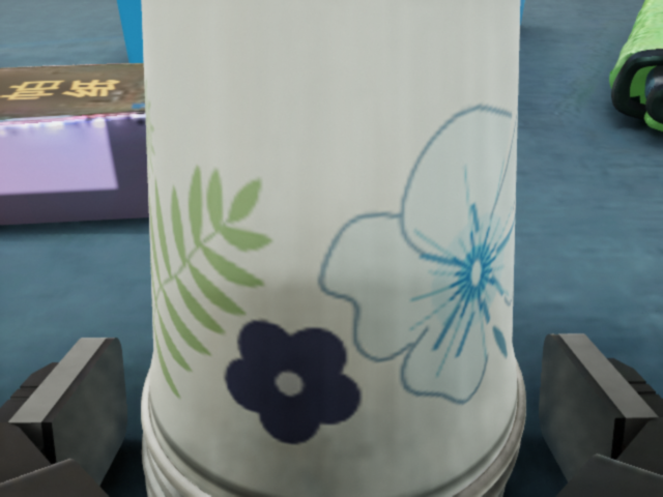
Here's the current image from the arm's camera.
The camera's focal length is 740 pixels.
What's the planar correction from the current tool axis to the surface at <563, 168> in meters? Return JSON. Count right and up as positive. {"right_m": 0.080, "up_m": 0.024}
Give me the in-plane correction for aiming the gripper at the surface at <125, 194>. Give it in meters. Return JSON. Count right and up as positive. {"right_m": -0.062, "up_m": 0.022}
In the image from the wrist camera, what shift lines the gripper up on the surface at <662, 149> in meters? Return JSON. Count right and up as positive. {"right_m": 0.120, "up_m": 0.029}
